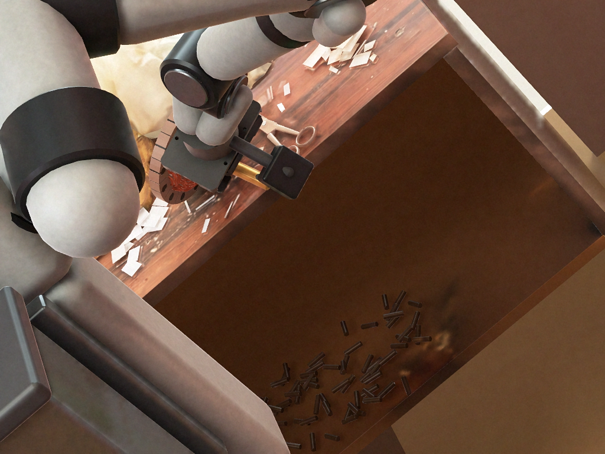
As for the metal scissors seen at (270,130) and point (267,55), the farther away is the metal scissors seen at (270,130).
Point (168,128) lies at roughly 205cm from the camera.
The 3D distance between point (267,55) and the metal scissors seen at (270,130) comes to 42cm.
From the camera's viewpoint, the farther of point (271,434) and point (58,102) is point (271,434).
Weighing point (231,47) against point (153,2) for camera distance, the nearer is point (153,2).
